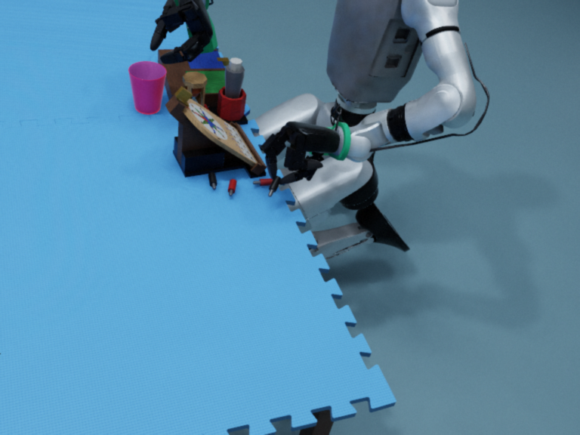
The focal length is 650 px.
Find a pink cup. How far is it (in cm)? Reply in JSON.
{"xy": [151, 77], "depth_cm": 132.4}
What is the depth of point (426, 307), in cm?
153.0
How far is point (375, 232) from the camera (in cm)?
146.1
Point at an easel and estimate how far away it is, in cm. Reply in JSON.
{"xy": [196, 152], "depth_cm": 118.2}
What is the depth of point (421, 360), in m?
1.409
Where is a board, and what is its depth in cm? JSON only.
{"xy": [204, 116], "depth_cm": 117.4}
